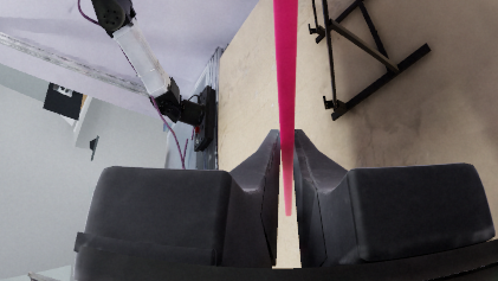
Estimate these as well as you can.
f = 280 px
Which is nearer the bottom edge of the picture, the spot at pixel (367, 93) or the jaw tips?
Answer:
the jaw tips
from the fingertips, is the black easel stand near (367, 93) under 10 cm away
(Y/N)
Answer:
N
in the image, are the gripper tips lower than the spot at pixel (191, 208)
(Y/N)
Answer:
N
